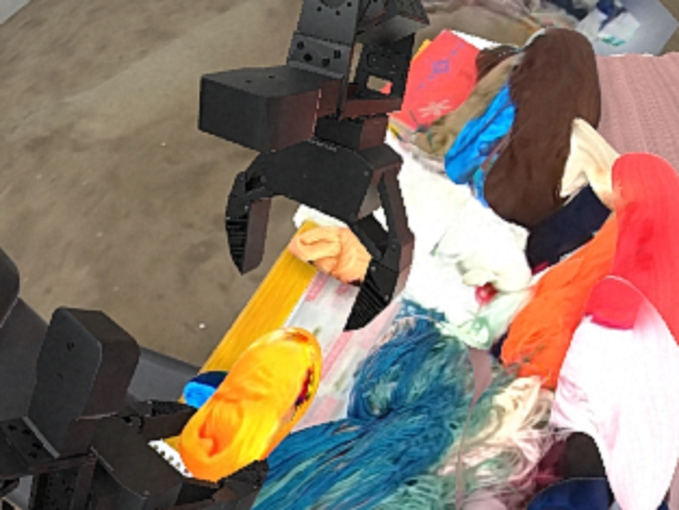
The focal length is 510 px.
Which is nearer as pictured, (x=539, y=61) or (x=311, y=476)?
(x=311, y=476)

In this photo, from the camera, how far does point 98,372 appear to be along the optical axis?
220 millimetres

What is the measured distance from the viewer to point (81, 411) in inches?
8.66

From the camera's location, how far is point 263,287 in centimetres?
71.6

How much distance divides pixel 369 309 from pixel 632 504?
24.6cm

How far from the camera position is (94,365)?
21.9 cm

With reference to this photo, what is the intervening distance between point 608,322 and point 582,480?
0.134m

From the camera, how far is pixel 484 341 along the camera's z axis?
24.14 inches

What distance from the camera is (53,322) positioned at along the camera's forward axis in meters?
0.237

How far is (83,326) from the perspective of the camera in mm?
226

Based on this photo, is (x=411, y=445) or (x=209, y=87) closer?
(x=209, y=87)

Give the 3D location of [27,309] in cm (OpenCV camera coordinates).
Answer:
(-34.2, 6.0, 48.8)

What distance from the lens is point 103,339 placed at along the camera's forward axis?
0.224 meters

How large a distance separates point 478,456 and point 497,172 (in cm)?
40.3

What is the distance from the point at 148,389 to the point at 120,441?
30.10 inches

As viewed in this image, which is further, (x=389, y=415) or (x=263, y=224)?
(x=389, y=415)

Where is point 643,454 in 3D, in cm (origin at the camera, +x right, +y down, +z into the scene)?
(22.8, 14.1, 31.3)
